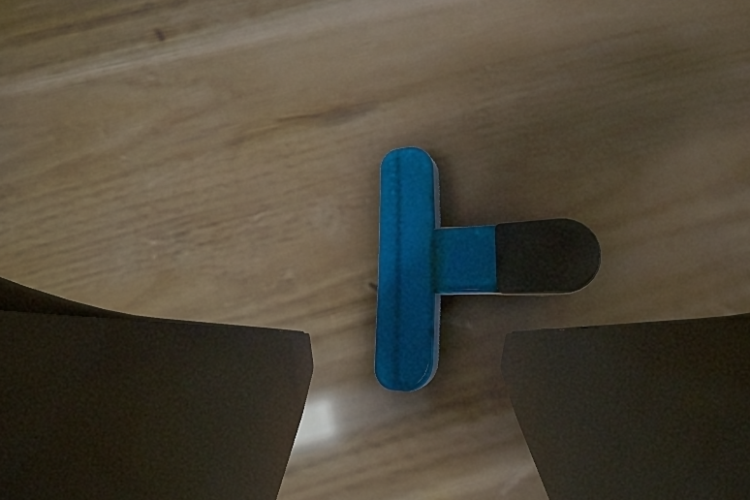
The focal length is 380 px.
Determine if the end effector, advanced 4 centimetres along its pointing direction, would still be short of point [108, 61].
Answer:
yes
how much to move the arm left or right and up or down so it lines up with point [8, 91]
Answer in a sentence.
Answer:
Translate 15.0 centimetres to the left and 5.0 centimetres up.
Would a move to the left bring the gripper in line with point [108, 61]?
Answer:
yes
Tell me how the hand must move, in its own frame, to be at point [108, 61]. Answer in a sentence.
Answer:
The fingertips will meet point [108, 61] after a gripper-frame move of 11.4 centimetres to the left, 6.0 centimetres up and 9.3 centimetres forward.
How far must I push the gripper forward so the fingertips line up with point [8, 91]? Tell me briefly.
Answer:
Something like 8.5 centimetres.
